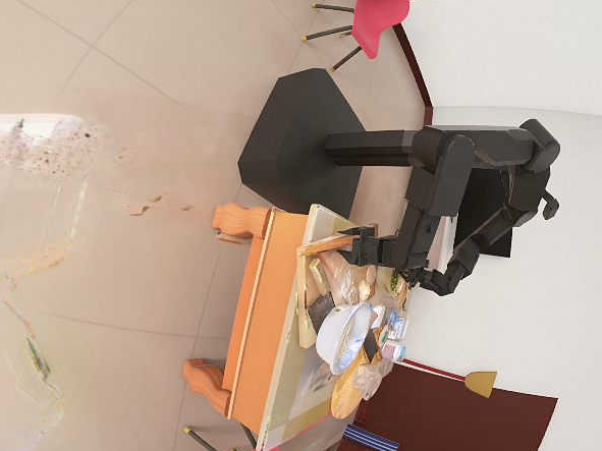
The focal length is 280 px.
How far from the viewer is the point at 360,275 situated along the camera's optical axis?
0.975 meters

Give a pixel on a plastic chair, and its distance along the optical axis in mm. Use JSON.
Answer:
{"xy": [378, 11], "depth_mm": 1279}

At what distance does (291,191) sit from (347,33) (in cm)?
126.1

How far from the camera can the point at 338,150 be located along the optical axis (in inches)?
44.96

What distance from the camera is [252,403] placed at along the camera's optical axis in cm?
76.9

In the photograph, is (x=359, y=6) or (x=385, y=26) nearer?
(x=359, y=6)

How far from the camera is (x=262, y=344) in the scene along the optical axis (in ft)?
2.632

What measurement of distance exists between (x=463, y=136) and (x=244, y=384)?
0.918m

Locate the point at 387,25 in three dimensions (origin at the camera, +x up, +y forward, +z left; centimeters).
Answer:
(122.8, 135.3, -52.2)

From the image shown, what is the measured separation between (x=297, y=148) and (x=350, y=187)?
1.508ft

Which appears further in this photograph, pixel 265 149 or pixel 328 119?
pixel 328 119

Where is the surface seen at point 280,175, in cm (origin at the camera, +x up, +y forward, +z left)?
(17.8, 98.4, 7.3)

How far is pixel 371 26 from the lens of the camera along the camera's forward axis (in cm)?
133.2

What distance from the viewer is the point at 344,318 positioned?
745 millimetres

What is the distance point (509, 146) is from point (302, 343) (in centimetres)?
75.3

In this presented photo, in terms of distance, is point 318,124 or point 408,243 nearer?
point 408,243

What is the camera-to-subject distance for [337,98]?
1224 mm

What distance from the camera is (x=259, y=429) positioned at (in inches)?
28.68
